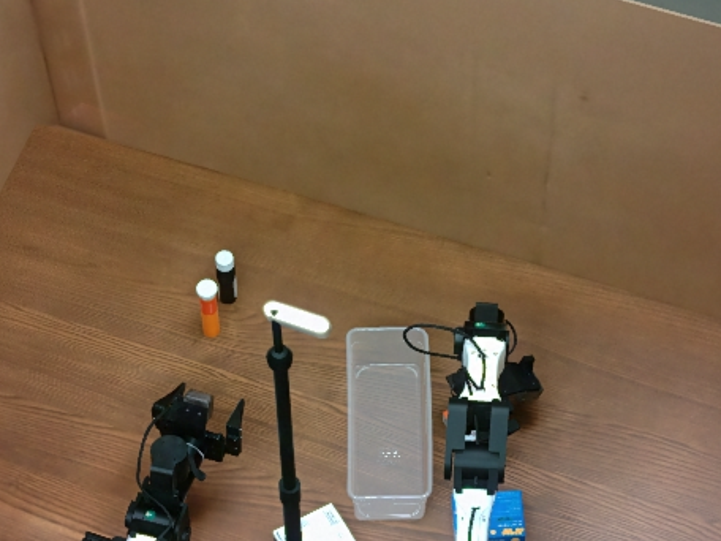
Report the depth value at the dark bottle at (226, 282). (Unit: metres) around 4.5 metres
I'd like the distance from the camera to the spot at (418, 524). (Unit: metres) around 4.3 metres
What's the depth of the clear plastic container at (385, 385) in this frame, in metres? around 4.5 metres
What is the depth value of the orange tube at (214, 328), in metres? around 4.5 metres
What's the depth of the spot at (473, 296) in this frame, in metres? around 4.6 metres
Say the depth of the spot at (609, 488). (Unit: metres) around 4.4 metres
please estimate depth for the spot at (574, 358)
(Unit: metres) around 4.5 metres
